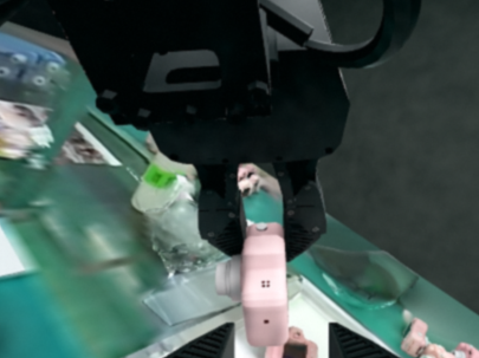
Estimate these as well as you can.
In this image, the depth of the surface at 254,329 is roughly 203 mm.
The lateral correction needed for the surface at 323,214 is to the right.
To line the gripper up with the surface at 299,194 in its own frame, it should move 11 mm right and 79 mm up.
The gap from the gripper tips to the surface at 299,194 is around 83 mm.
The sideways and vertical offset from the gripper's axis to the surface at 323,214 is 27 mm right and 65 mm up.
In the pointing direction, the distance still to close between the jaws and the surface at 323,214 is 42 mm.
